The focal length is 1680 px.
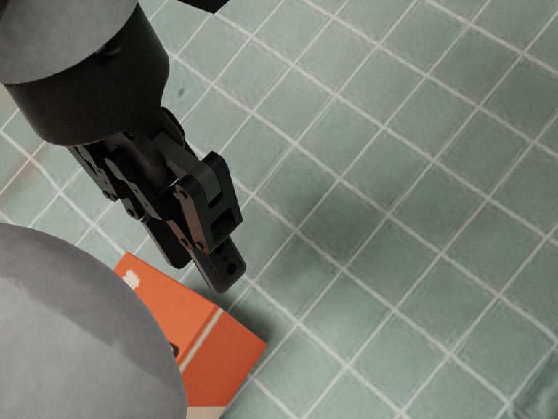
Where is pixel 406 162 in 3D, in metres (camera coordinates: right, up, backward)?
(0.069, 0.025, -0.907)

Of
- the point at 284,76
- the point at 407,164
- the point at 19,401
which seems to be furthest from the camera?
the point at 284,76

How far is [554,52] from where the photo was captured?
88.7cm

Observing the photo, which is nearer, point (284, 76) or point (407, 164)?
point (407, 164)

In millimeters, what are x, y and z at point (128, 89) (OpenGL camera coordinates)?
(-70, 56, -782)

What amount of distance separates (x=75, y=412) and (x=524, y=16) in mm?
542

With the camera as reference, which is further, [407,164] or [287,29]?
[287,29]

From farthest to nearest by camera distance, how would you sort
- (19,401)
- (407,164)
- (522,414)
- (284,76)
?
(284,76)
(407,164)
(522,414)
(19,401)

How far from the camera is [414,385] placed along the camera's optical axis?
0.83 metres

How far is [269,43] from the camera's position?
102.1cm

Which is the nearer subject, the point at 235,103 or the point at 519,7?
the point at 519,7

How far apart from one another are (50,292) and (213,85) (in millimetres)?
605

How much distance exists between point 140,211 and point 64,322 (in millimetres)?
452

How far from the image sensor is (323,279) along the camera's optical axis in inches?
35.37

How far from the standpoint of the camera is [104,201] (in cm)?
103.5

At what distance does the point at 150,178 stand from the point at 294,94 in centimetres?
18.8

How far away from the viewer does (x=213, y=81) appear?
1033mm

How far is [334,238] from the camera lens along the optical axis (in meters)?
0.91

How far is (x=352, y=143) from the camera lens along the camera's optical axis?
93.7cm

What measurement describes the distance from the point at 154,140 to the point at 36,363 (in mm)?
385

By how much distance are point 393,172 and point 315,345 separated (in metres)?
0.10

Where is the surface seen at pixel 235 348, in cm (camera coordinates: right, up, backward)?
(-2.3, -7.3, -88.3)

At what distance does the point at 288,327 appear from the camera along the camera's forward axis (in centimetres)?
89.6
